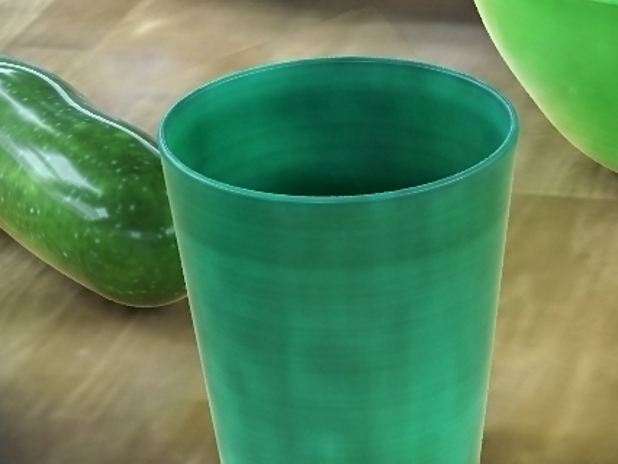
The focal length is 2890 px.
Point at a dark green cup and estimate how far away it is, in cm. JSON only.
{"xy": [283, 176], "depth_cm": 63.6}
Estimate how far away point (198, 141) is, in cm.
61.7
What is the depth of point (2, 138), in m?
0.721
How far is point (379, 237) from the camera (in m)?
0.570
